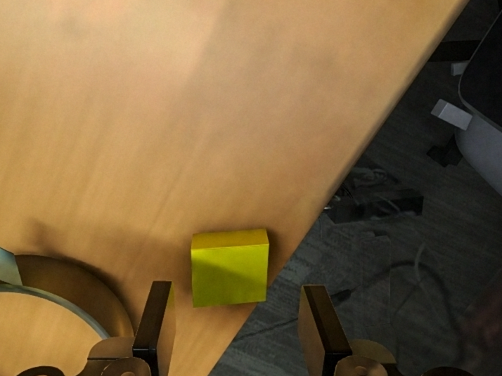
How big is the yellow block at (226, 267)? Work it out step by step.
True span ≈ 2.9 cm
Edge pixels: (191, 270), (267, 265)
Span in pixels = √((267 - 191)² + (270 - 265)²) = 76 px
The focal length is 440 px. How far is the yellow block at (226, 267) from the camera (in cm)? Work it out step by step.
Distance = focal length × true span / span in pixels = 440 × 2.9 / 76 = 16.8 cm
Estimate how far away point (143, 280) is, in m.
0.186
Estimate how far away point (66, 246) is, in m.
0.178
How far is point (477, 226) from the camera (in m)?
1.148
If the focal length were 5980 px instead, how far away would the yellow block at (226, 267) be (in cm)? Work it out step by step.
Distance = focal length × true span / span in pixels = 5980 × 2.9 / 76 = 228.2 cm
